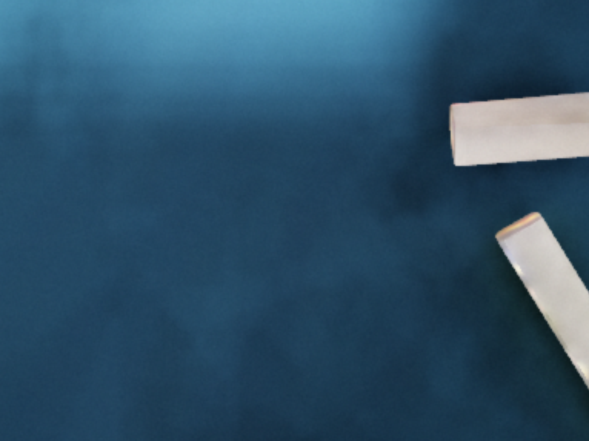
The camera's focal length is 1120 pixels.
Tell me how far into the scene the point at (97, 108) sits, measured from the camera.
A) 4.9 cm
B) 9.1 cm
B
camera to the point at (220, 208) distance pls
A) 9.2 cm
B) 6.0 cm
A
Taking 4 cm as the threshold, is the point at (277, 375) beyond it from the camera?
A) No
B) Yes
B
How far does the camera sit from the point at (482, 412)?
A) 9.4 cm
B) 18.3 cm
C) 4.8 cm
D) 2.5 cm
A
